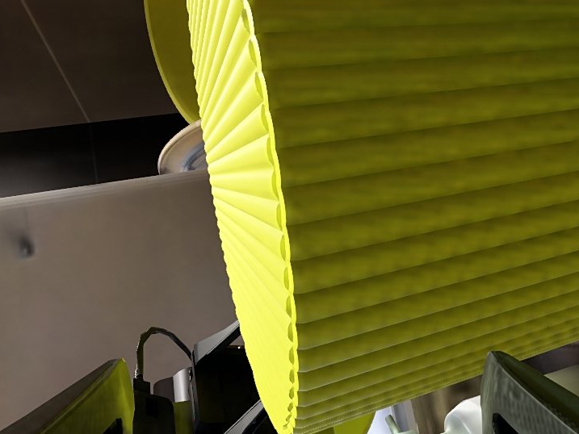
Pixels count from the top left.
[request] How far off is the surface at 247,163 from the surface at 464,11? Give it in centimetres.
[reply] 7.8 centimetres
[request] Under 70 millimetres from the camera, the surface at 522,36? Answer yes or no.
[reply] no
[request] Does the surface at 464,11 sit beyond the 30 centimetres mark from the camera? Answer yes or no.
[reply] no
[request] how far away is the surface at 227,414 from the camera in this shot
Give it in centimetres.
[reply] 36.8 centimetres
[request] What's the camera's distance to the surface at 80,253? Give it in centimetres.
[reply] 58.3 centimetres
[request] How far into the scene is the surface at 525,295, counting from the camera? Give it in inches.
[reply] 5.8 inches
